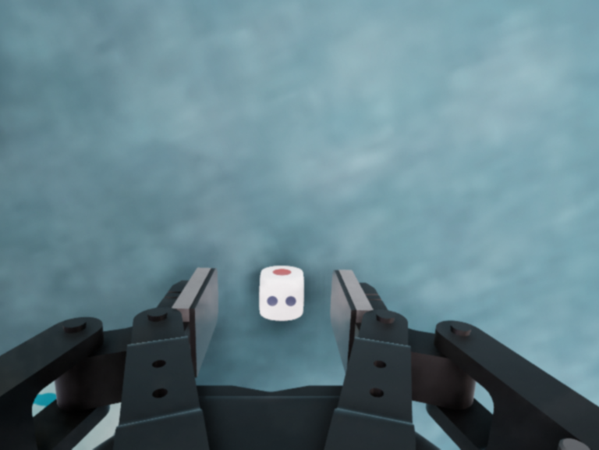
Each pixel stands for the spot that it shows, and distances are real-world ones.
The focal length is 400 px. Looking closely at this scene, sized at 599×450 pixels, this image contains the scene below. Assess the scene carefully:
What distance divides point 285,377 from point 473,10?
169 mm

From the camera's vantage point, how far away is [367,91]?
0.504 ft

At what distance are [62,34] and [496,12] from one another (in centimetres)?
16.0

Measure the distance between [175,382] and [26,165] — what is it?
0.129 metres

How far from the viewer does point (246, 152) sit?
15.7cm

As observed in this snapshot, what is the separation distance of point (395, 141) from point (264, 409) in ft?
0.386

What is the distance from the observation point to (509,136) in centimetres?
16.0

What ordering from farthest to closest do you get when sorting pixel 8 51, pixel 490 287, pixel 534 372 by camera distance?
pixel 490 287, pixel 8 51, pixel 534 372

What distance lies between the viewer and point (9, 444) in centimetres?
7.5

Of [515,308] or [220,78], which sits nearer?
[220,78]

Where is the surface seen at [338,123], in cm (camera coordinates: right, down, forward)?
(1.6, -4.0, 15.6)

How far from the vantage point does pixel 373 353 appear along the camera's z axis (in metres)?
0.082

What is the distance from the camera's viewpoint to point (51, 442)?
0.087 m

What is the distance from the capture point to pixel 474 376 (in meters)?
0.090

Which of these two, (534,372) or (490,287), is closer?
(534,372)

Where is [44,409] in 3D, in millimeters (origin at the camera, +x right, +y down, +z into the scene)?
(-62, 45, 97)

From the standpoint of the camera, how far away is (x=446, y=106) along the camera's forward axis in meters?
0.156
